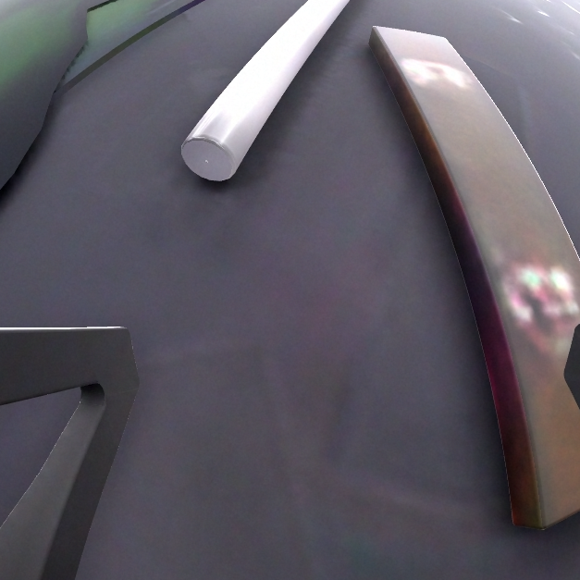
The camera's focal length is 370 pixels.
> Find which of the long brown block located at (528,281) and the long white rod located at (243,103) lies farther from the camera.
The long white rod.
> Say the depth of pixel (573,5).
44.6 centimeters.
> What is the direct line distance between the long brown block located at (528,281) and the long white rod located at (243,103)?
12.1 centimeters.
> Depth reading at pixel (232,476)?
9.3 centimeters.
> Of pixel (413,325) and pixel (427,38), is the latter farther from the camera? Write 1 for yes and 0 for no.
1
